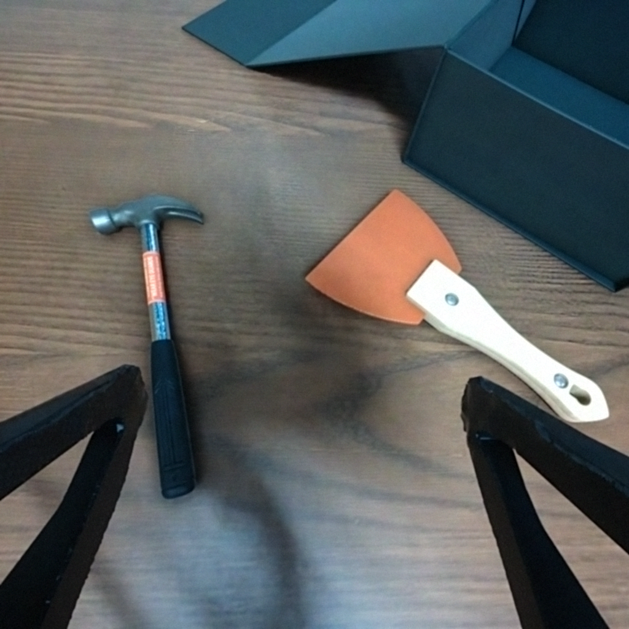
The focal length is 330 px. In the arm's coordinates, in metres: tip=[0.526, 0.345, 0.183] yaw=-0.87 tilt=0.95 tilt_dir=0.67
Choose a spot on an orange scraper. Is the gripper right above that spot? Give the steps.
Orange scraper: at (421, 271)
Going straight down, the gripper lands at: (298, 416)
Error right in the image ≈ 0.073 m
Error up in the image ≈ 0.091 m
Image right, in the arm's axes = (cos(yaw), sin(yaw)) = (cos(-0.87), sin(-0.87)) = (0.645, -0.764)
Image up, in the arm's axes = (-sin(yaw), cos(yaw)) = (0.764, 0.645)
Move = error right × image right + error up × image up = 0.073 × (0.645, -0.764) + 0.091 × (0.764, 0.645) = (0.117, 0.003) m
Target = tip + move = (0.526, 0.345) + (0.117, 0.003) = (0.643, 0.348) m
Length of the move = √(0.117² + 0.003²) = 0.117 m
Lined up (within 0.02 m)? 0.117 ≥ 0.02, so no
